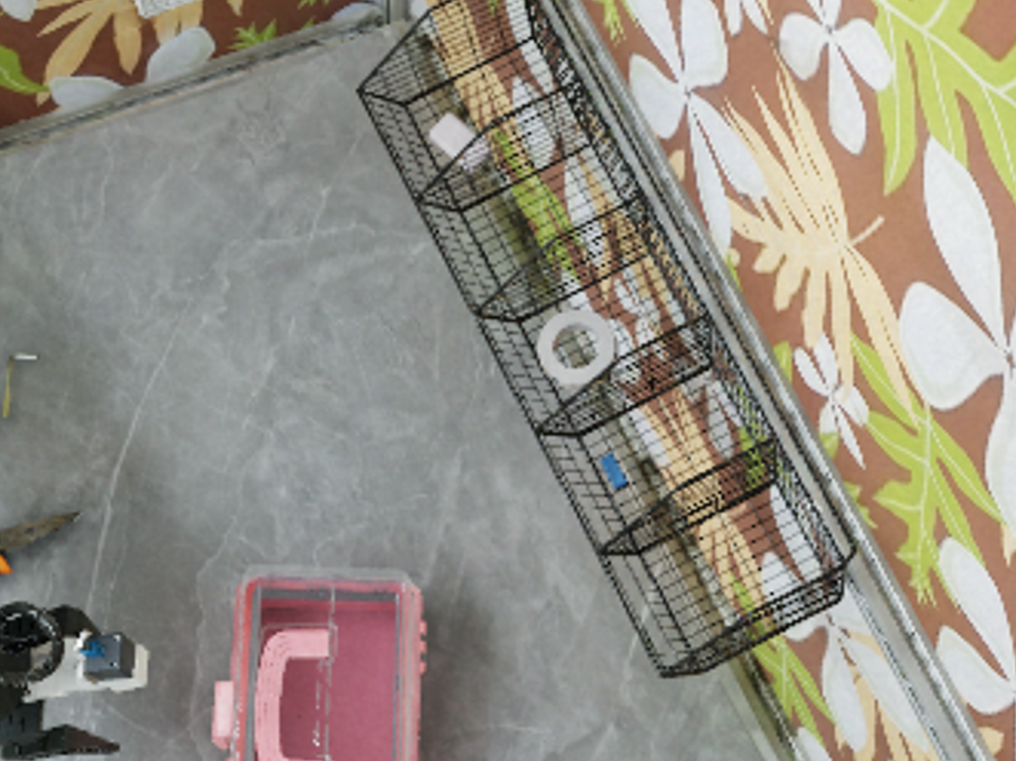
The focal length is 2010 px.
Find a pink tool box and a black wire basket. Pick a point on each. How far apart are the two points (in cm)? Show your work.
Pink tool box: pixel (333, 691), depth ~ 165.5 cm
Black wire basket: pixel (802, 609), depth ~ 153.1 cm
Gap in the image plane ~ 38.7 cm
Depth gap = 165.5 - 153.1 = 12.4 cm
Straight-line distance = sqrt(gap in the image plane**2 + depth gap**2) = sqrt(38.7**2 + 12.4**2) = 40.6 cm
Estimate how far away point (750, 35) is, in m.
1.326
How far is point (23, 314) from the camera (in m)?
1.844
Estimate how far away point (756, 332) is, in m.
1.526
